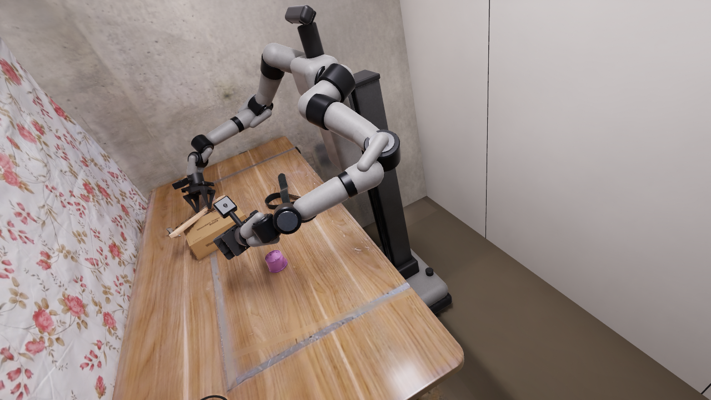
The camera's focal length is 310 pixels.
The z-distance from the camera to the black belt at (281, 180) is 53.1 in.
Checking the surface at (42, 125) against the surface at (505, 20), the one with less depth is the surface at (42, 125).
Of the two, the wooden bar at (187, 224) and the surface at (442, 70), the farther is the surface at (442, 70).
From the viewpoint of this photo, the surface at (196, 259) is 42.2 in away.
